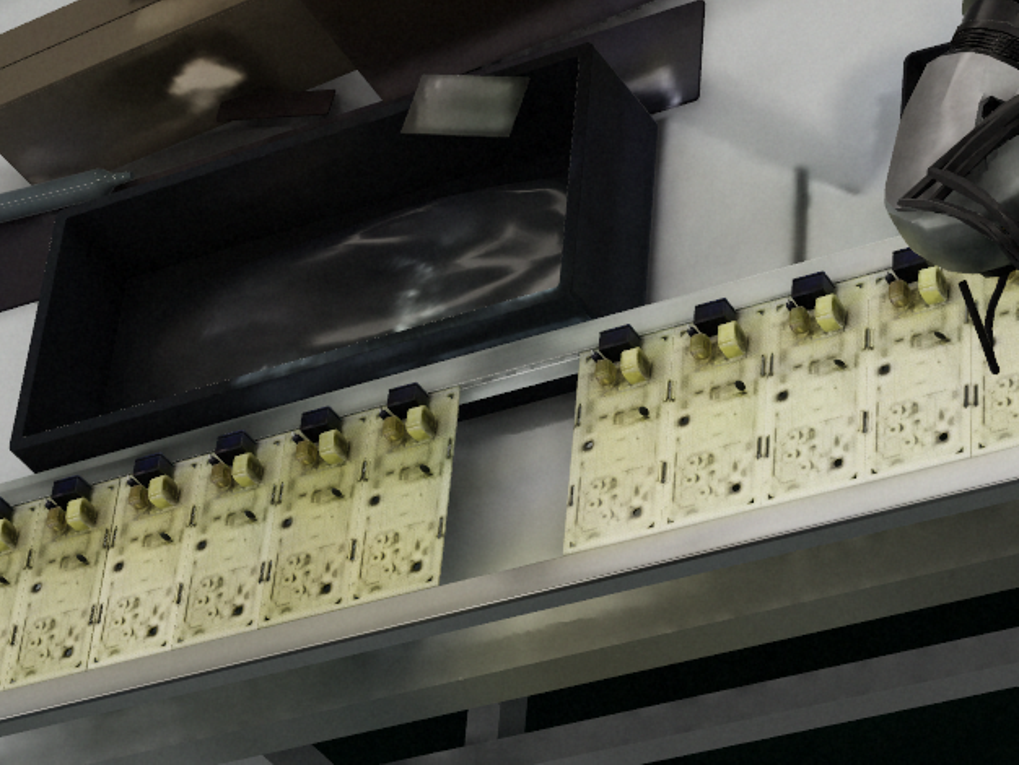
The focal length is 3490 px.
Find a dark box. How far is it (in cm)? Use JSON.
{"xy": [606, 241], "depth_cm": 221.1}
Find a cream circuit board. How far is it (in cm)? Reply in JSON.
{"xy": [337, 484], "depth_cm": 220.2}
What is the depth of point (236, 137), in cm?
256.1
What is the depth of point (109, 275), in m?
2.497
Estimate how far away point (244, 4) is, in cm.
248.2
